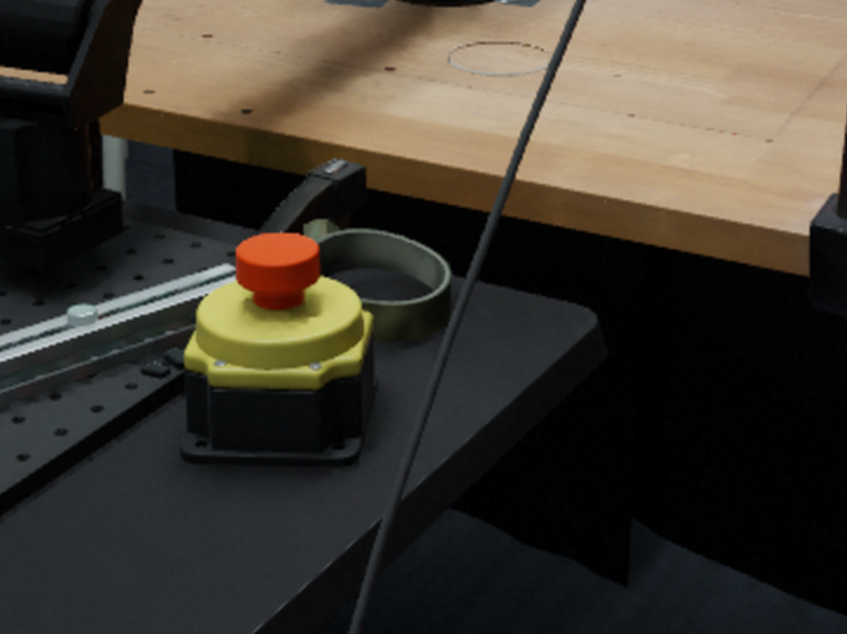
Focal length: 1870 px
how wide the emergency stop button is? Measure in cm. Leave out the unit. 8.7
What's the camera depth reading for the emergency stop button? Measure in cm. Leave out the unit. 86.8
